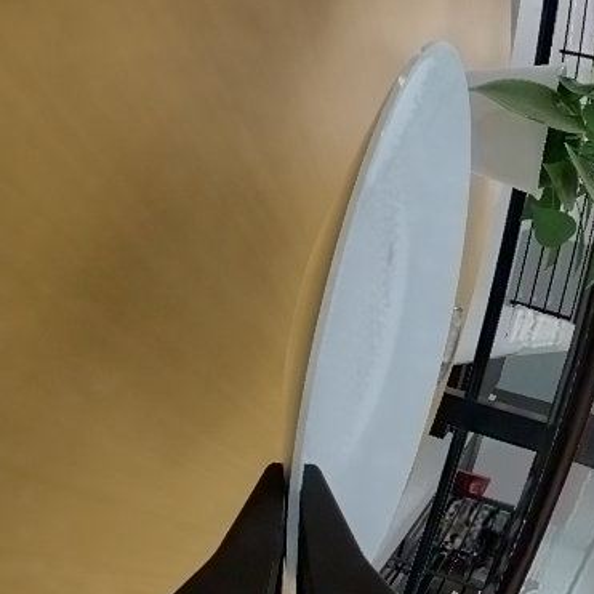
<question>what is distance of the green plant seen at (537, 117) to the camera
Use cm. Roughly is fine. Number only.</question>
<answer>34</answer>
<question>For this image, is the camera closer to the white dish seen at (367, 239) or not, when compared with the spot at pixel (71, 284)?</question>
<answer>Yep</answer>
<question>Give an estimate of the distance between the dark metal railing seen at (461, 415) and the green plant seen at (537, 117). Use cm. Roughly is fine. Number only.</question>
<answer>79</answer>
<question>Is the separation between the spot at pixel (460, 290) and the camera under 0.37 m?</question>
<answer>Nope</answer>
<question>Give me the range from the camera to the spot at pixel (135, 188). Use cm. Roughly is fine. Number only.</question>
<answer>21</answer>
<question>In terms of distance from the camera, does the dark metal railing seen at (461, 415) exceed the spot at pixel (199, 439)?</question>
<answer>Yep</answer>
